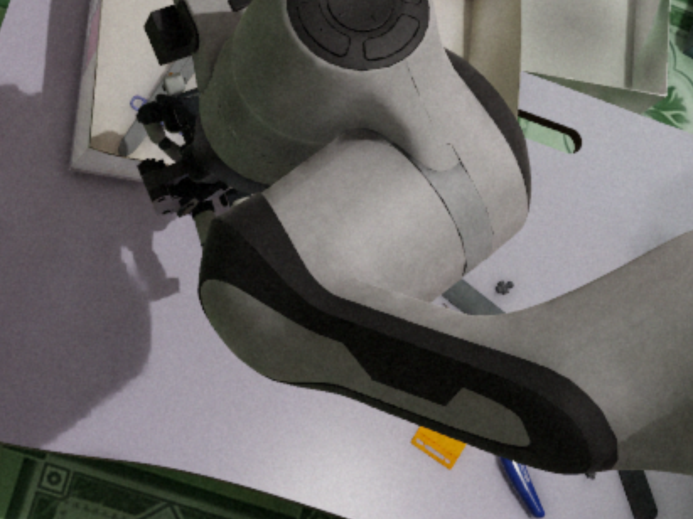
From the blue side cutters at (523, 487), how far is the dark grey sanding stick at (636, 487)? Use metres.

0.09 meters

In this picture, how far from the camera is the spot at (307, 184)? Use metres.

0.87 meters

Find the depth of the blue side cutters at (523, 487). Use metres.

1.31 meters

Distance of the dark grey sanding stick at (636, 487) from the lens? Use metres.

1.34 meters

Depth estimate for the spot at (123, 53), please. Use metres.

1.31 meters

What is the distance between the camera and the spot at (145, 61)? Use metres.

1.31 meters

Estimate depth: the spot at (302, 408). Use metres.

1.29 meters

